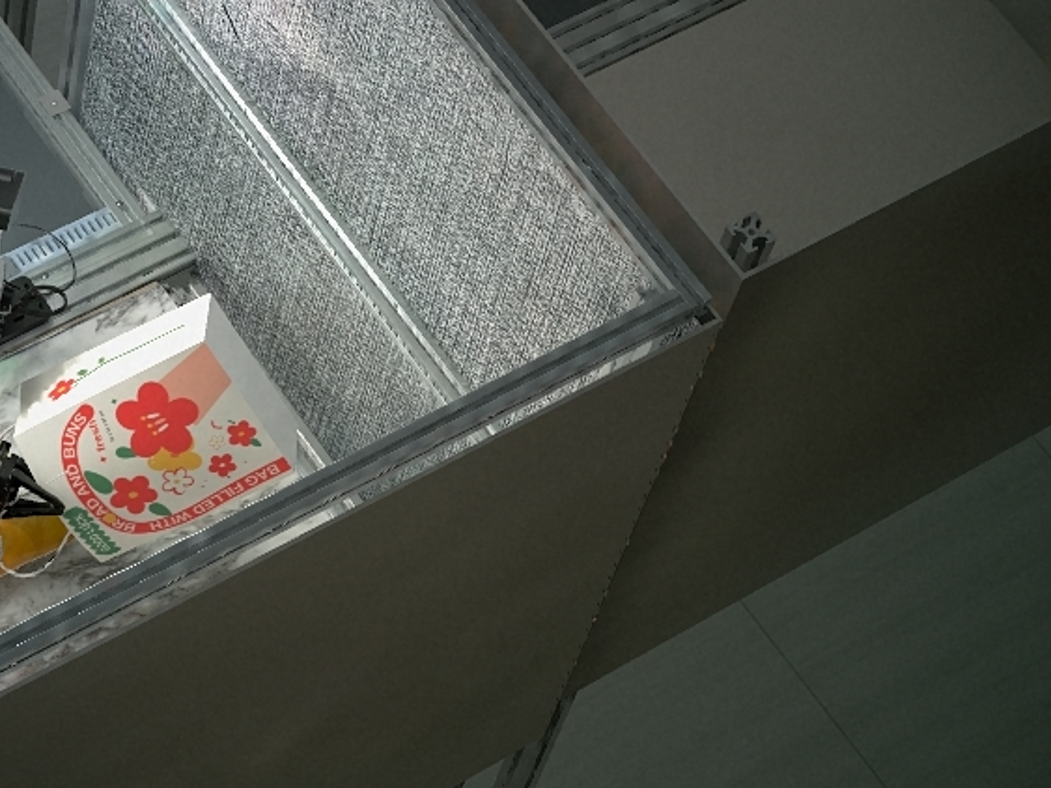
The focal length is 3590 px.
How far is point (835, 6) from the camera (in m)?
5.123
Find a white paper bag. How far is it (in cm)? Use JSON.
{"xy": [88, 428], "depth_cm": 424.9}
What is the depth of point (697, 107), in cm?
499.4
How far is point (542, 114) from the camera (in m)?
3.780
